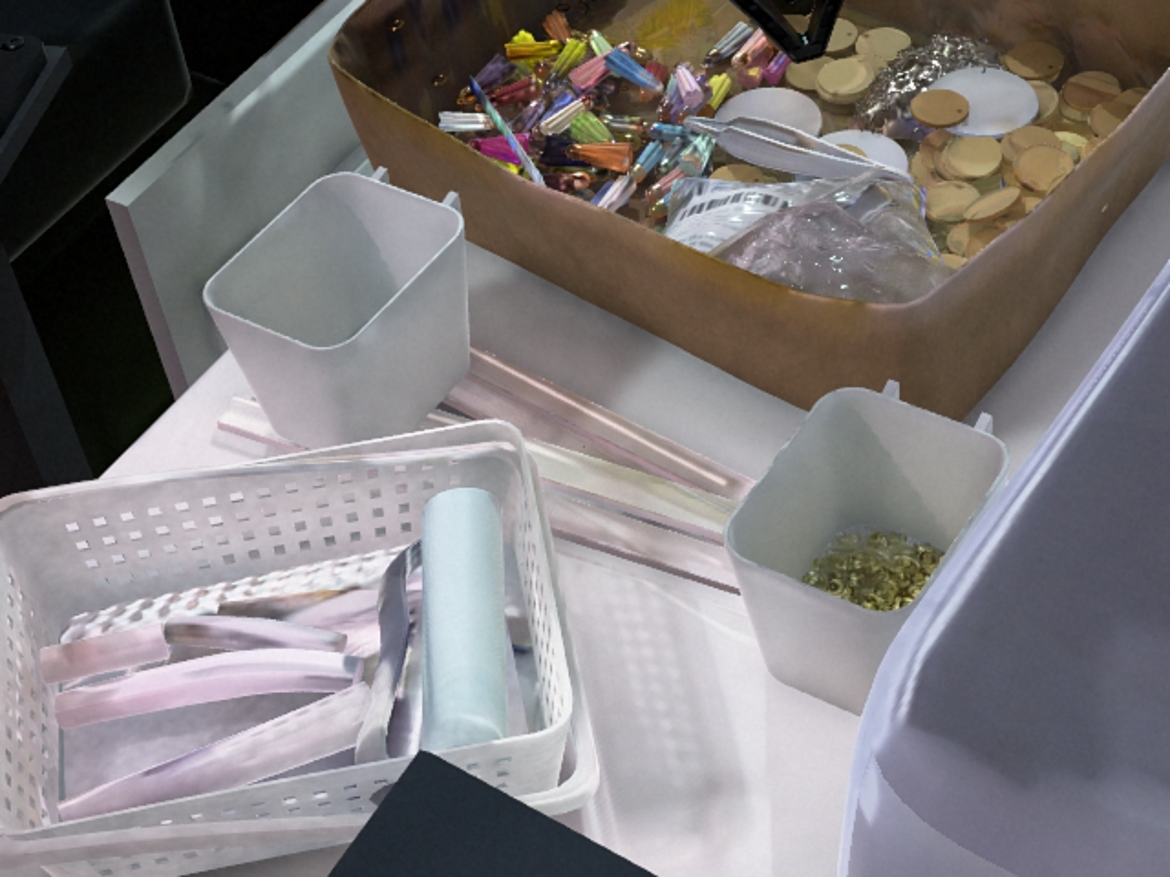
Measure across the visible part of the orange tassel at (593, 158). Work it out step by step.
True size ≈ 3.0 cm
Opposite edges: (569, 158), (632, 158)
Apparent size = 632 − 569 = 63 px
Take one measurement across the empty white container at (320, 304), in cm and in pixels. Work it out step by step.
True size ≈ 10.4 cm
Opposite edges: (219, 329), (467, 287)
Apparent size = √((467 − 219)² + (329 − 287)²) = 252 px
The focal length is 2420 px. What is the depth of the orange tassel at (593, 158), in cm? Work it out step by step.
Distance from the camera = focal length × true size / apparent size = 2420 × 3.0 / 63 = 115.2 cm
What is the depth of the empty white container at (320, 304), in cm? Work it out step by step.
Distance from the camera = focal length × true size / apparent size = 2420 × 10.4 / 252 = 99.9 cm
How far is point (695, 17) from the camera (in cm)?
120.5
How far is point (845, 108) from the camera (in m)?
1.144
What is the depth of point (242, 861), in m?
0.894
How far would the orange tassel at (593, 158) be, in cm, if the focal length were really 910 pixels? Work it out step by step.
Distance from the camera = focal length × true size / apparent size = 910 × 3.0 / 63 = 43.3 cm
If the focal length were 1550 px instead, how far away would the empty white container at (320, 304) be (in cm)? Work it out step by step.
Distance from the camera = focal length × true size / apparent size = 1550 × 10.4 / 252 = 64.0 cm
